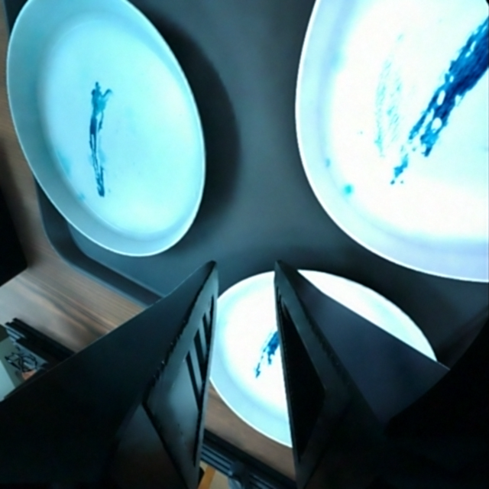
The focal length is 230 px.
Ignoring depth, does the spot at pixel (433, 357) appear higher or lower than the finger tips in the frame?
Lower.
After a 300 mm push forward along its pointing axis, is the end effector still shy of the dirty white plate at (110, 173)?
No.
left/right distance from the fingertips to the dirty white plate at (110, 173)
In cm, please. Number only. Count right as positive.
-12.1
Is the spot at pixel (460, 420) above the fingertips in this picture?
No.
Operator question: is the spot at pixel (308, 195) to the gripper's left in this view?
No.
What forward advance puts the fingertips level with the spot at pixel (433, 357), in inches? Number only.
0.3
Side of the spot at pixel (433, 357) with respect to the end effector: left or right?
right
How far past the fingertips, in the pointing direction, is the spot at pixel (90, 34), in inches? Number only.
5.5
